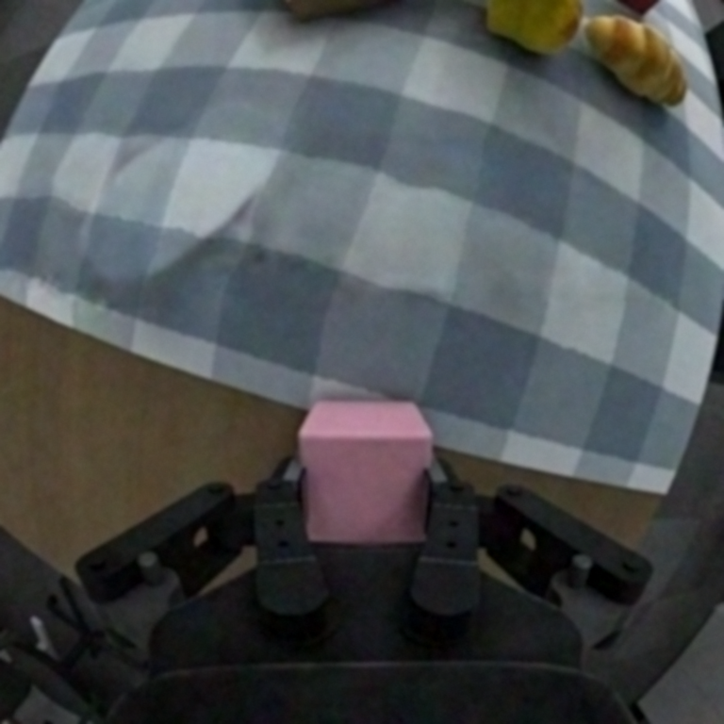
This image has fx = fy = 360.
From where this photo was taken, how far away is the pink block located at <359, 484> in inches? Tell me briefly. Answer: 5.0 in or so.
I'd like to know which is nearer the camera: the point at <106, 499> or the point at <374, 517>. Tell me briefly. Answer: That would be the point at <374, 517>.
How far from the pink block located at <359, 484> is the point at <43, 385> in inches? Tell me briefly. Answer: Close to 8.7 in.
